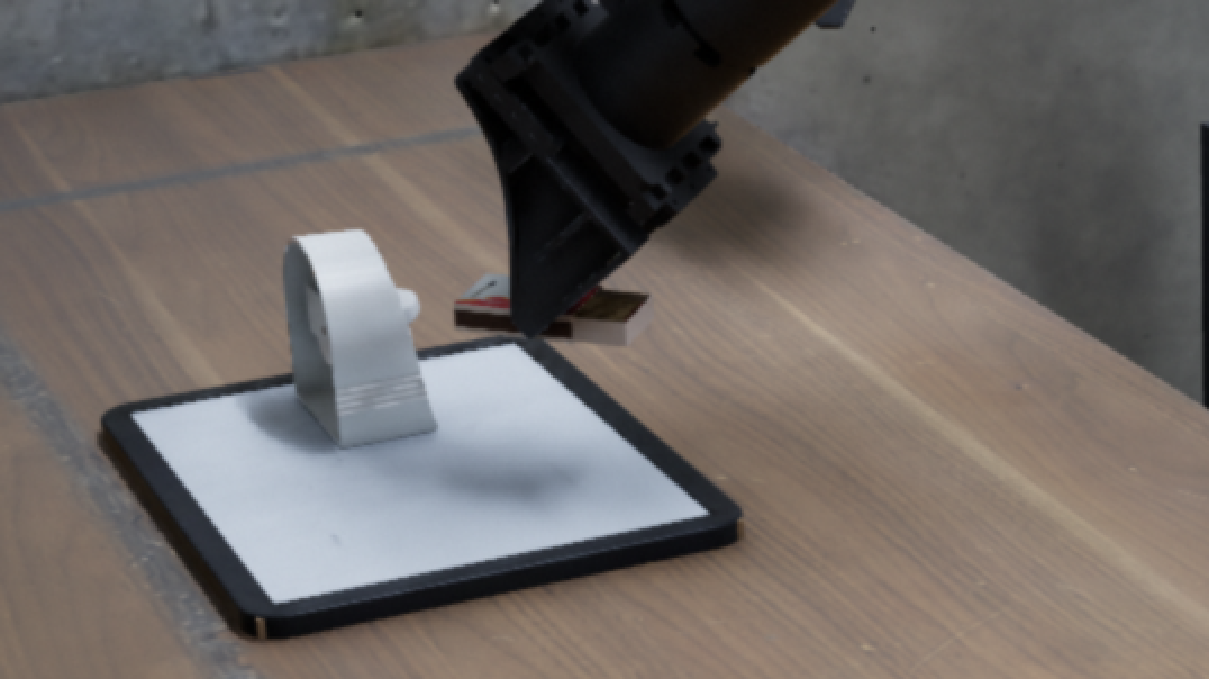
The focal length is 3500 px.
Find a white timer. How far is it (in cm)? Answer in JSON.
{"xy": [331, 309], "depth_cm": 153.8}
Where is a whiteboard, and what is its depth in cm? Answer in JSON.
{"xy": [520, 513], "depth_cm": 147.4}
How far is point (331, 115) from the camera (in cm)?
213.0
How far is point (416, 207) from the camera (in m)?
1.937
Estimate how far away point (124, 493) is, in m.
1.550
